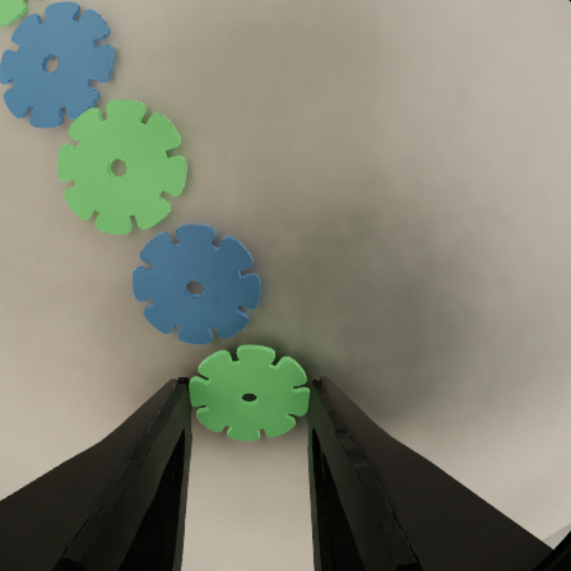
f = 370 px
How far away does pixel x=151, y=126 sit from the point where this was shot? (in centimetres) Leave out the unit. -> 7.6
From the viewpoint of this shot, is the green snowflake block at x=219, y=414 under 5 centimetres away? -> No
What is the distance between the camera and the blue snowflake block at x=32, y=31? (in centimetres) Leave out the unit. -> 6.2
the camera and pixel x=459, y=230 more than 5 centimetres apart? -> Yes
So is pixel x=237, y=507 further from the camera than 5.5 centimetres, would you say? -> Yes
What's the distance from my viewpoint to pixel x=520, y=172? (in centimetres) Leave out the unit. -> 8.6
